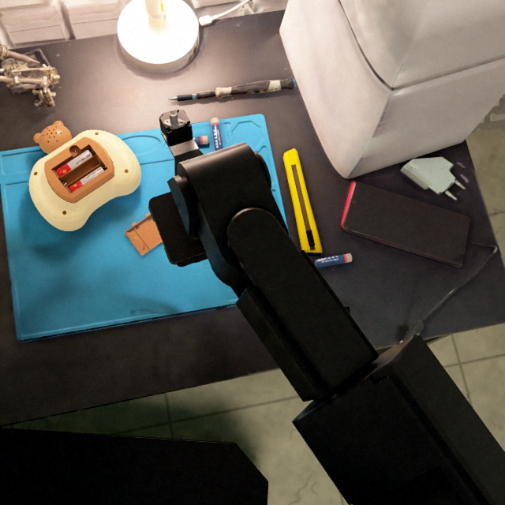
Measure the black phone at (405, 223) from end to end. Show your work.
Real size: about 15.1 cm
Edge pixels: (344, 204), (466, 242)
Size in the image = sqrt((466 - 344)^2 + (242 - 204)^2) = 128 px
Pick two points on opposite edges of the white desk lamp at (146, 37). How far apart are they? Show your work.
Real size: about 9.8 cm
Edge pixels: (118, 37), (198, 37)
Size in the image = 198 - 118 = 80 px
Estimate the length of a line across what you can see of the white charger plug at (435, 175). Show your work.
Real size: about 4.4 cm
Edge pixels: (425, 189), (447, 160)
Size in the image = sqrt((447 - 425)^2 + (189 - 160)^2) = 36 px
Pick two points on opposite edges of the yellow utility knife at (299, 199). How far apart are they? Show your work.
Real size: about 13.3 cm
Edge pixels: (287, 151), (313, 256)
Size in the image = sqrt((313 - 287)^2 + (256 - 151)^2) = 108 px
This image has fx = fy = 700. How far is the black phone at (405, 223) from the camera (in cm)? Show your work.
Depth = focal length * real size / size in the image = 700 * 15.1 / 128 = 82.6 cm
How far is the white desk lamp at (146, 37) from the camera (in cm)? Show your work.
Depth = focal length * real size / size in the image = 700 * 9.8 / 80 = 85.8 cm
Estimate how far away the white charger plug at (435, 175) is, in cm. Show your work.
Depth = focal length * real size / size in the image = 700 * 4.4 / 36 = 85.6 cm
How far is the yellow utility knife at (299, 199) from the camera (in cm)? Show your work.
Depth = focal length * real size / size in the image = 700 * 13.3 / 108 = 86.2 cm
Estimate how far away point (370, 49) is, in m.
0.621
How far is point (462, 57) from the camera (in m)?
0.621
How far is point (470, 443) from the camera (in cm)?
50.4
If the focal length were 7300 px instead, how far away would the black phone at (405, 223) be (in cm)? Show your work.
Depth = focal length * real size / size in the image = 7300 * 15.1 / 128 = 861.2 cm
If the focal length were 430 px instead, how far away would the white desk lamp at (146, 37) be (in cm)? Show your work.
Depth = focal length * real size / size in the image = 430 * 9.8 / 80 = 52.7 cm
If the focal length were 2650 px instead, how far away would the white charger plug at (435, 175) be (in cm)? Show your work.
Depth = focal length * real size / size in the image = 2650 * 4.4 / 36 = 323.9 cm
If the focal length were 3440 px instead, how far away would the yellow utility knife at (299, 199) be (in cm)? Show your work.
Depth = focal length * real size / size in the image = 3440 * 13.3 / 108 = 423.6 cm
